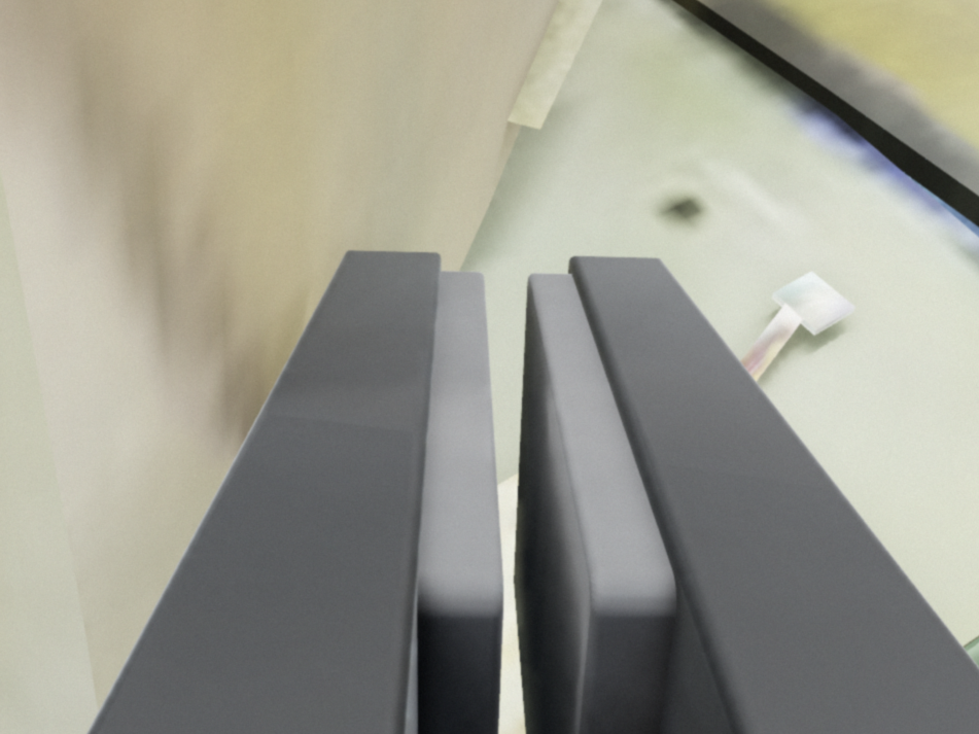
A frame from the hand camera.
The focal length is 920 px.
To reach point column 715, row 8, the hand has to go right.
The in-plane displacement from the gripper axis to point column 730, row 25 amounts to 39 mm to the right and 24 mm up.
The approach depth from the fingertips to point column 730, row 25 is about 88 mm.
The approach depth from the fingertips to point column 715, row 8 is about 92 mm.
